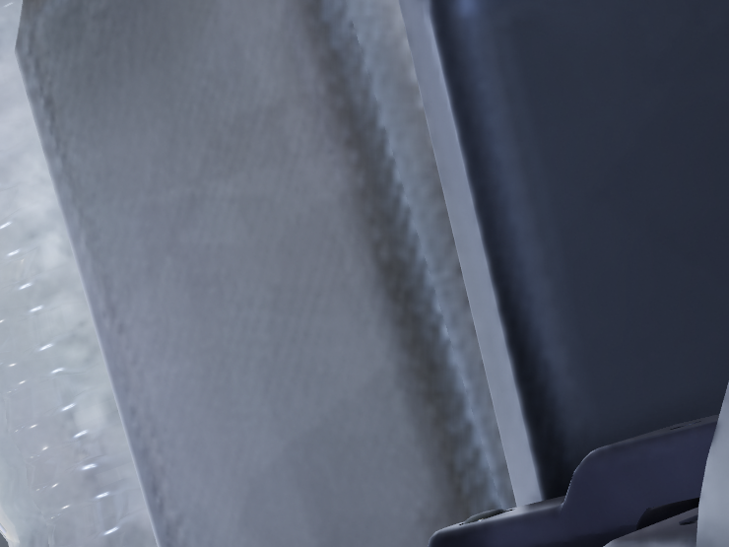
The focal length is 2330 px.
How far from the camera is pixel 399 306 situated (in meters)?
0.357

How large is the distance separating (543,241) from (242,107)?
6.27 inches

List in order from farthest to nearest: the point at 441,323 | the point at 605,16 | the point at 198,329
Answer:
the point at 198,329 → the point at 441,323 → the point at 605,16

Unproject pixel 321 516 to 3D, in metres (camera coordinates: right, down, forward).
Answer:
(-0.007, 0.039, 0.376)

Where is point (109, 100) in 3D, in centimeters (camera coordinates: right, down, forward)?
(-4.4, -3.0, 40.1)

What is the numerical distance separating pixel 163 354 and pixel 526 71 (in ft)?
0.628

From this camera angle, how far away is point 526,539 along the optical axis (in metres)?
0.204

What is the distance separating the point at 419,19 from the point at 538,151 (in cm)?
2.4

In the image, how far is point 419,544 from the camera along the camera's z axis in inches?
14.18

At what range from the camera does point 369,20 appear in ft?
1.177

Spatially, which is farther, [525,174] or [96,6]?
[96,6]

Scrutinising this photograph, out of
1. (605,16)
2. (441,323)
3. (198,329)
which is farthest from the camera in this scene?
(198,329)

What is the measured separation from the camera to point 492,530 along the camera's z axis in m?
0.208

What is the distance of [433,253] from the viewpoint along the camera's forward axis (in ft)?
1.163

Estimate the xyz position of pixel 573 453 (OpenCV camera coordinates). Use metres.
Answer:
(0.021, 0.018, 0.229)

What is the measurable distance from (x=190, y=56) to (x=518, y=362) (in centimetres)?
16.7

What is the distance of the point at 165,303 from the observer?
0.397m

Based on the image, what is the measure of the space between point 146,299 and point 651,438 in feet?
0.721

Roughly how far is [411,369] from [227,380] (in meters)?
0.044

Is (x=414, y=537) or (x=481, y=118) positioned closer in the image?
(x=481, y=118)

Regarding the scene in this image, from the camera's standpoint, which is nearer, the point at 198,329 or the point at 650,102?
the point at 650,102

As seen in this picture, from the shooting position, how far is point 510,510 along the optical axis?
220 millimetres

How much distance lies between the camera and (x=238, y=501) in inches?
15.37
